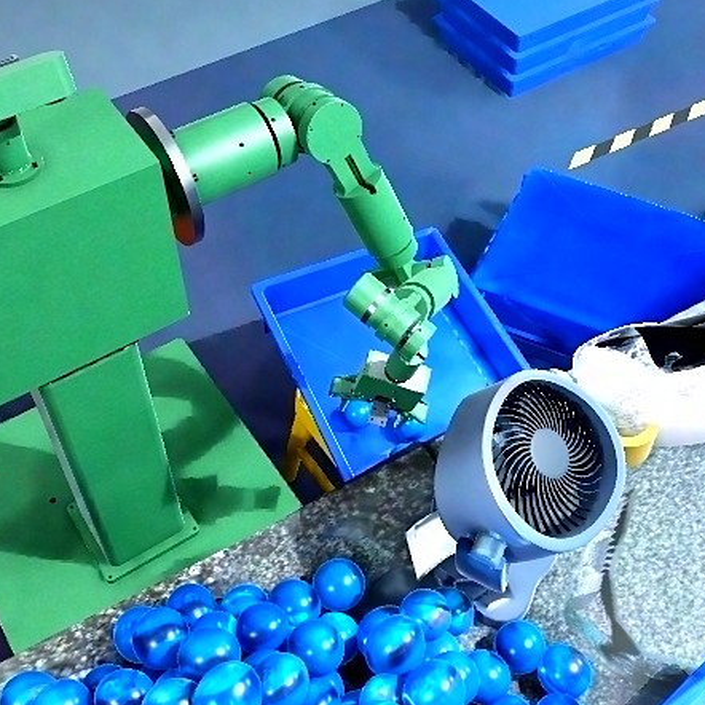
Prompt: I need to know which is nearer the camera, the surface at (263, 487) or the blue ball at (342, 595). Use a full sentence.
Response: Of the surface at (263, 487) and the blue ball at (342, 595), the camera is closer to the blue ball at (342, 595).

Prompt: Which lies at a shorter distance from the camera: the surface at (240, 546) or the grey table fan at (554, 439)? Use a full sentence.
Response: Looking at the surface at (240, 546) and the grey table fan at (554, 439), the camera sits closer to the grey table fan at (554, 439).

Prompt: If I'm looking through this camera, how far away is the surface at (622, 359)? Round it. Use a full sentence.
Response: In camera coordinates, the surface at (622, 359) has a depth of 5 ft.

